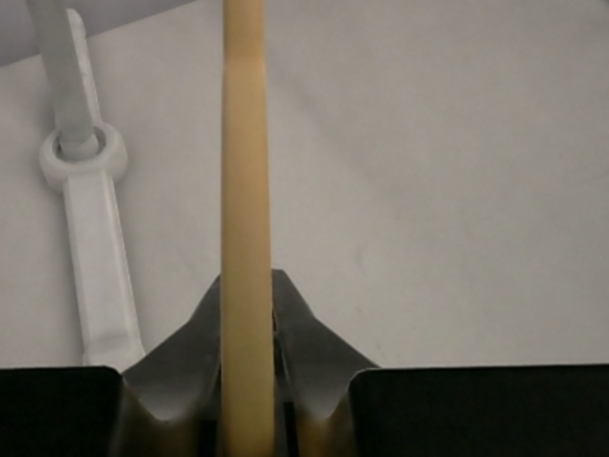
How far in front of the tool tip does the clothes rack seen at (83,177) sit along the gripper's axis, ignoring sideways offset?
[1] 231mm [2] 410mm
1

